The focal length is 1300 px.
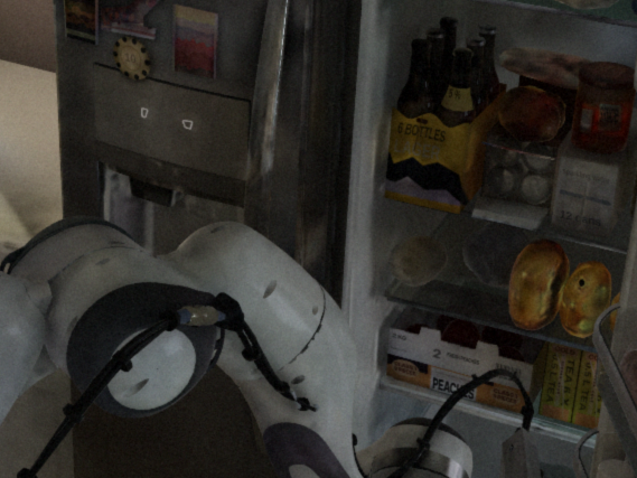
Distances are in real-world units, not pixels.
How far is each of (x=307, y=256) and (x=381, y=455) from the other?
0.552 metres

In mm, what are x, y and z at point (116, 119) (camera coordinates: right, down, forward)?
(-277, -165, 1789)

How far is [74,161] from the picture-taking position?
1873 millimetres

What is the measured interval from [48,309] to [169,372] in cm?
11.5

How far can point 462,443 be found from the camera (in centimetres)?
125.6

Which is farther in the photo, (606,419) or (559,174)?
(559,174)

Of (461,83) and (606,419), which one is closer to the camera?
(606,419)

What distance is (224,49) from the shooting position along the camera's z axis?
5.445 ft

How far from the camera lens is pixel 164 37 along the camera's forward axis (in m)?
1.694

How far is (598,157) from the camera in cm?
179.8

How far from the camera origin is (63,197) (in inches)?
75.51

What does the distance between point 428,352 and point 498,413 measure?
14.6 centimetres

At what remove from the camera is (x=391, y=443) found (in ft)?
4.117

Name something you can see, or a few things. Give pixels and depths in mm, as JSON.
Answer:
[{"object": "elongated pinkish-brown food", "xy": [546, 62], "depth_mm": 1901}, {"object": "refrigerator", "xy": [290, 82], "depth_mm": 1644}, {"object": "bottles", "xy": [432, 54], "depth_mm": 1872}]

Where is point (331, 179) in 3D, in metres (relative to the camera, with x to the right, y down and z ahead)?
(0.019, -0.082, 1.789)

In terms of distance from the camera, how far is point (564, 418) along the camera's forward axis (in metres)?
2.039

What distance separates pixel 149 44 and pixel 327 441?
77.6 centimetres

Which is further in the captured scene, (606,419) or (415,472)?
(606,419)
